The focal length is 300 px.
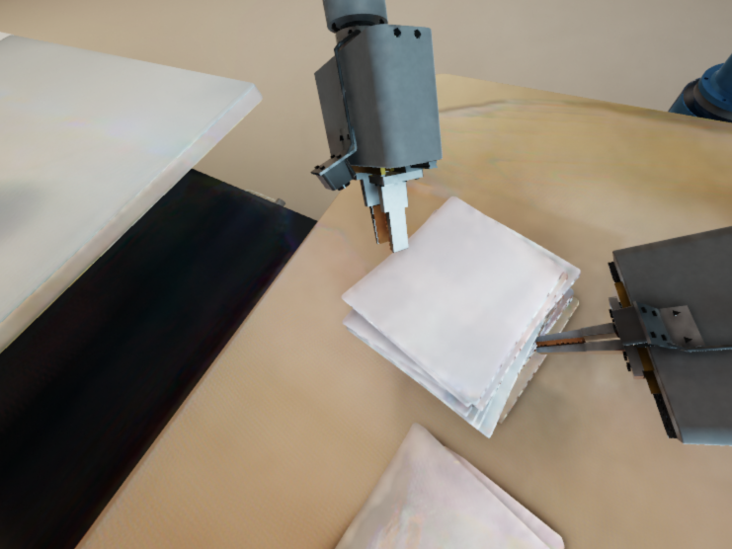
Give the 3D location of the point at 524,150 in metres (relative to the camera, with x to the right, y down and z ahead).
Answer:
(0.241, -0.187, 0.383)

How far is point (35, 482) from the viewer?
56.1 cm

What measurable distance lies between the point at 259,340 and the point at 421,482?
232 millimetres

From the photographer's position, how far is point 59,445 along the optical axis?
1.876 feet

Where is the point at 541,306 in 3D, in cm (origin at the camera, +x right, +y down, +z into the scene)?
(15.4, 2.4, 23.5)

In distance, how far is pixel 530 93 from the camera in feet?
1.365

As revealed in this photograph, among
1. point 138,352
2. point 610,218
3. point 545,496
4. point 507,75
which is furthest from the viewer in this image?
point 507,75

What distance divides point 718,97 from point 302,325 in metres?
0.771

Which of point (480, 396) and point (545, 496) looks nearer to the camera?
point (480, 396)

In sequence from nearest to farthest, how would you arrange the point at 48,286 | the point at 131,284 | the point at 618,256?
the point at 618,256 < the point at 48,286 < the point at 131,284

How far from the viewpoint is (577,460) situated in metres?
0.260

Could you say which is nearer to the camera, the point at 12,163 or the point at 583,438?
the point at 583,438

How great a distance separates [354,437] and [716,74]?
814 millimetres

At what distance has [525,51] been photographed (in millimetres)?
1424

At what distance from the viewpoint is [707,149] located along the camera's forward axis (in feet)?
0.977

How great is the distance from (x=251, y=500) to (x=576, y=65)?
2.064 metres

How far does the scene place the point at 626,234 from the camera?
30.1 centimetres

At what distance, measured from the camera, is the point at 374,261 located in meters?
0.394

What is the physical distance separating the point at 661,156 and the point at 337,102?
42.9 centimetres

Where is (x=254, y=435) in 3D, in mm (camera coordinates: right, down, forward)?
(-99, 156, 364)

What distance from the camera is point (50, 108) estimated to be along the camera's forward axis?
76.7 centimetres

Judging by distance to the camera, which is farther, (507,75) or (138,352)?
(507,75)

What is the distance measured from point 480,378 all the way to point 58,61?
1254 mm
